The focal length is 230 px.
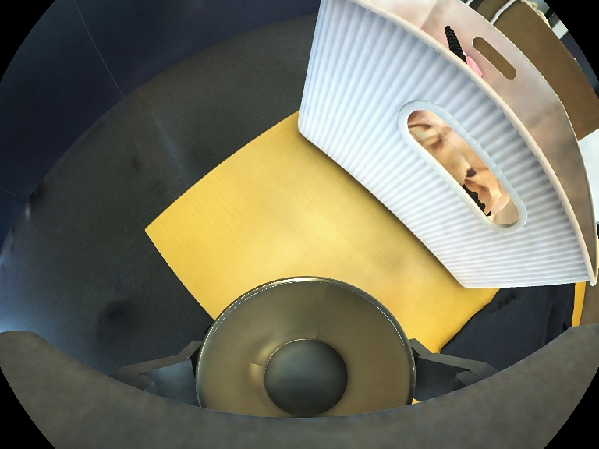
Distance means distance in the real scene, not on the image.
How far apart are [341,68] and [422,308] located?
8.93 inches

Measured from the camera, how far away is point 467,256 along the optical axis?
6.57 inches

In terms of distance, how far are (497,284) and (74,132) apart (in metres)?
1.952

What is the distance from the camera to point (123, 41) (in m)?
0.741

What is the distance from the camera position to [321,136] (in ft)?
0.652

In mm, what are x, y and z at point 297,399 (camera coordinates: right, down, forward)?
(-1, 94, 97)

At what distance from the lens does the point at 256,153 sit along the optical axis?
21.8 centimetres

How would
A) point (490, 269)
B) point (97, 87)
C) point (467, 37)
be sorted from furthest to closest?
point (97, 87) → point (467, 37) → point (490, 269)

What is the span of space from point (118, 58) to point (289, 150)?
5.058 ft

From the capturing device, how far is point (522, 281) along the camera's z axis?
124 mm

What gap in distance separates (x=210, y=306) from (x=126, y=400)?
0.160 m

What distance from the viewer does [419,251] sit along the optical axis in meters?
0.217

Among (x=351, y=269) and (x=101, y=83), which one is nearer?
(x=351, y=269)

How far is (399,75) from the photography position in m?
0.099

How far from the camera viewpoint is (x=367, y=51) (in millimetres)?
101

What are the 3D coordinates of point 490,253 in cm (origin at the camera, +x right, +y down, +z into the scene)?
(15.6, 2.4, 14.1)

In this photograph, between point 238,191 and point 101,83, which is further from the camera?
point 101,83
